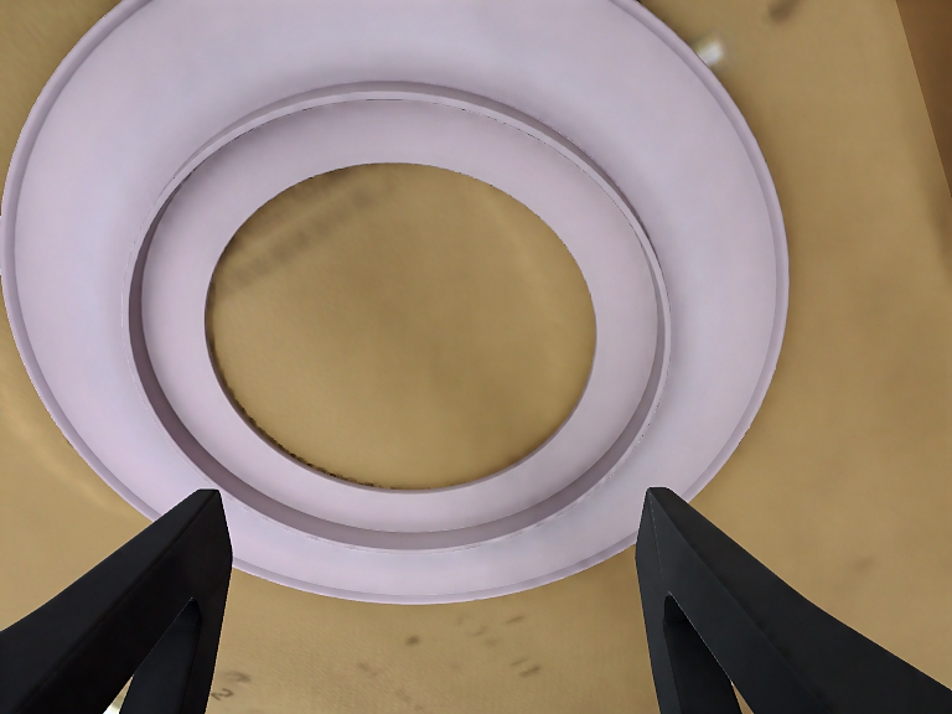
the pale lilac ring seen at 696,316 forward distance from tips along the approach axis	0.09 m
distance from fingertips to point 269,422	0.12 m
L/R of point 674,352 w.r.t. gripper	Right
lens-to-point 674,352 distance	0.20 m
tool tip to point 524,563	0.14 m
the pale lilac ring horizontal side vs hand	Right
